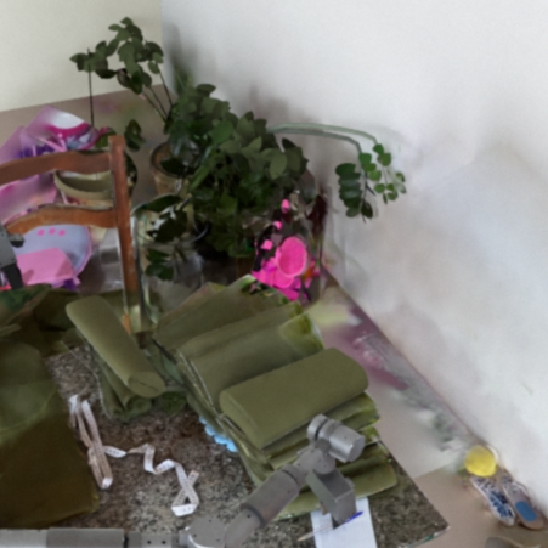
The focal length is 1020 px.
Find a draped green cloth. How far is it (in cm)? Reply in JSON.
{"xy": [10, 384], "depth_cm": 229.8}
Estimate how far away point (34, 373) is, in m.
2.336
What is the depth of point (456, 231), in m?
3.155
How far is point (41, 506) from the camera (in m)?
2.104
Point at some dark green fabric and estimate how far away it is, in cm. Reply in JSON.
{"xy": [33, 469], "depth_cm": 216.7}
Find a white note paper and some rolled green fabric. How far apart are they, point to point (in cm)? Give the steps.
White note paper: at (342, 547), depth ≈ 214.3 cm
Rolled green fabric: at (90, 312), depth ≈ 235.2 cm
Difference across the image ≈ 78.8 cm
Depth difference = 235.2 - 214.3 = 20.9 cm
Total distance = √(difference across the image² + depth difference²) = √(78.8² + 20.9²) = 81.5 cm
